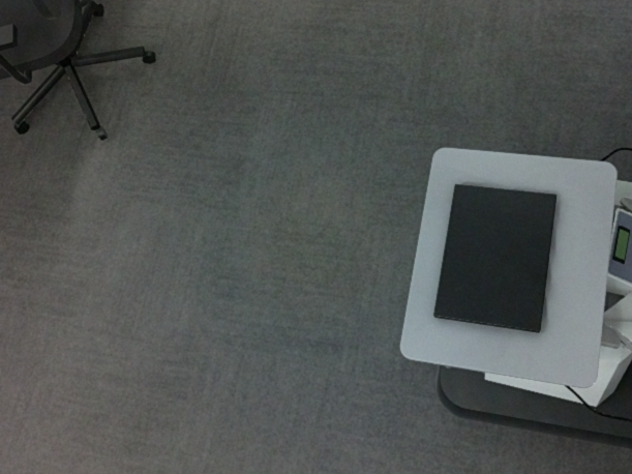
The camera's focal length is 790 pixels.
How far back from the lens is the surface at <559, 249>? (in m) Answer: The surface at <559, 249> is at a depth of 1.75 meters.
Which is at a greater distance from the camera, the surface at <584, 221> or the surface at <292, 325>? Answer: Comparing the surface at <292, 325> and the surface at <584, 221>, the more distant object is the surface at <292, 325>.
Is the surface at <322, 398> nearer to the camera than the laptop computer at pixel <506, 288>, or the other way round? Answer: Between the surface at <322, 398> and the laptop computer at pixel <506, 288>, the nearer to the camera turns out to be the laptop computer at pixel <506, 288>.
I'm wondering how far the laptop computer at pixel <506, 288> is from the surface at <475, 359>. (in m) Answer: The distance from the surface at <475, 359> to the laptop computer at pixel <506, 288> is 0.17 meters.
